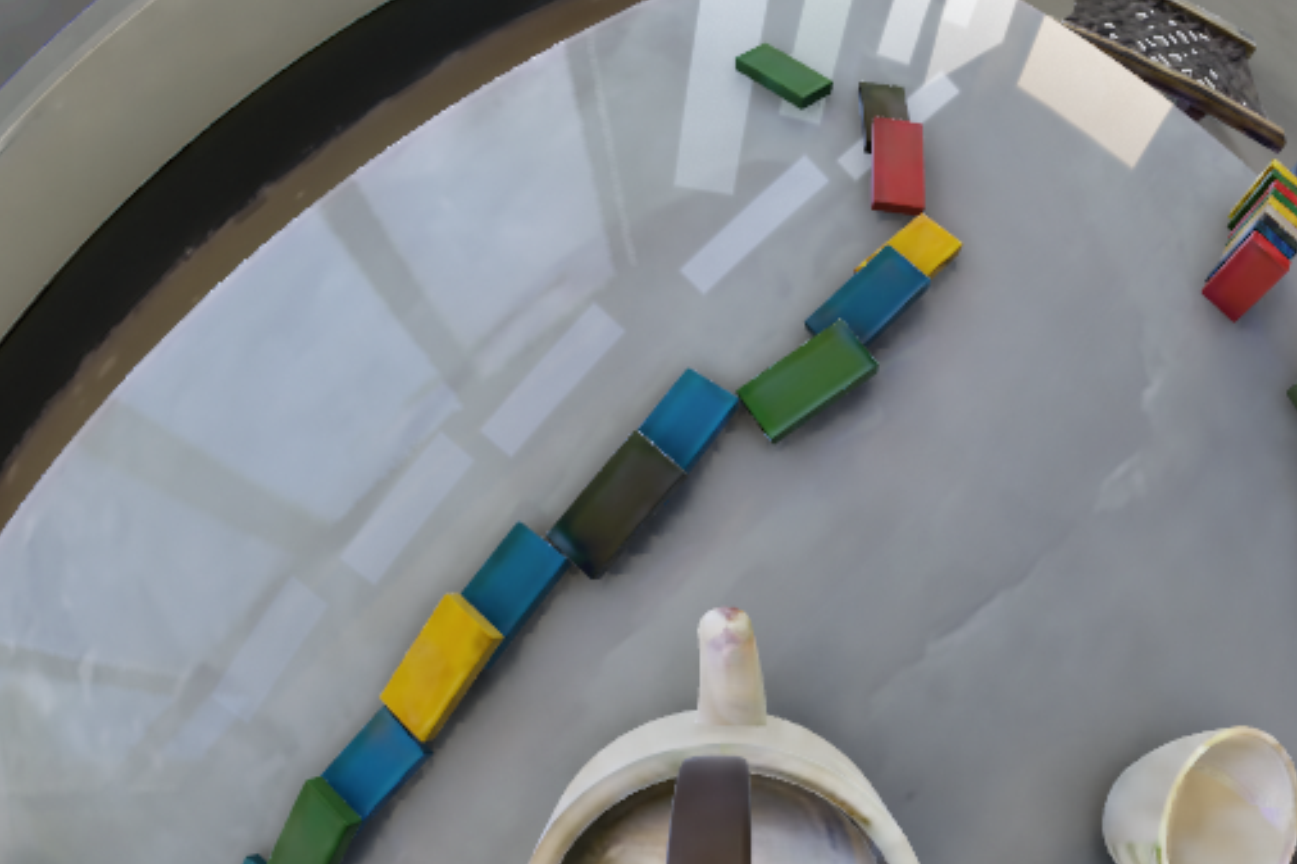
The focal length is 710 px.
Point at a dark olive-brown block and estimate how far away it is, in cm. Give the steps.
Position in the image: (598, 506)
Edge pixels: (571, 558), (662, 451)
Size in pixels = sqrt((662 - 571)^2 + (558 - 451)^2) = 140 px
Real size: about 4.4 cm
Distance from the camera = focal length * real size / size in pixels = 710 * 4.4 / 140 = 22.3 cm
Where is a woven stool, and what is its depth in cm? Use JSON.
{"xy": [1236, 93], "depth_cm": 55.2}
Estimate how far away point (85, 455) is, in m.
0.237
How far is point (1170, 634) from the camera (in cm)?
21.6
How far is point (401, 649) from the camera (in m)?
0.215
